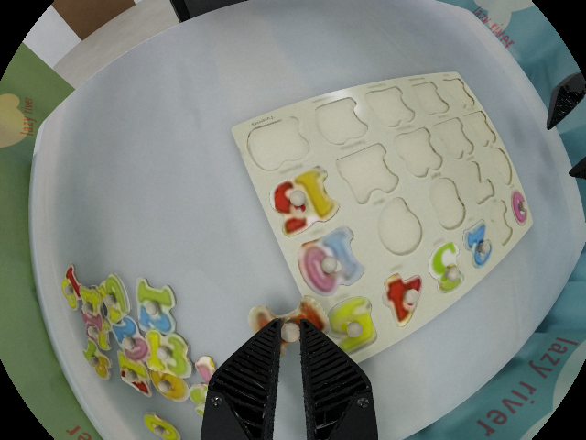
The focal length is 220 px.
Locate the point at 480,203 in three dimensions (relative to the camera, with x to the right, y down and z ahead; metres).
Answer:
(0.188, -0.016, 0.169)

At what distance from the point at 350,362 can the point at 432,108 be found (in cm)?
23.9

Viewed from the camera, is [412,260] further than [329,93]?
No

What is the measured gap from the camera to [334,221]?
0.534 ft

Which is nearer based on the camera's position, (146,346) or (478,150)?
(146,346)

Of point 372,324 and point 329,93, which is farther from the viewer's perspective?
point 329,93

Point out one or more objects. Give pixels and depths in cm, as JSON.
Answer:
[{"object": "puzzle board", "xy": [424, 194], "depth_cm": 16.6}]

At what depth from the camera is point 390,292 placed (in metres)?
0.155

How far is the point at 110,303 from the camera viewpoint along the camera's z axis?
0.145 meters

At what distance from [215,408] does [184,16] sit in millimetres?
499

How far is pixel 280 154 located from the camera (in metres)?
0.173

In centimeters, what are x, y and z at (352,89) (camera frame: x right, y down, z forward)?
(5.6, -12.3, 18.0)

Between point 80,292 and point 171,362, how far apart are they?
12.9 cm

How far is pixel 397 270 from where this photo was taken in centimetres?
15.8

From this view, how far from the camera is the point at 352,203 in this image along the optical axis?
165 millimetres

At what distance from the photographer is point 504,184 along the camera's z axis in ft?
0.556

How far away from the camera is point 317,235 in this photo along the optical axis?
0.161 metres

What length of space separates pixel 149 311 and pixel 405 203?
0.226 meters
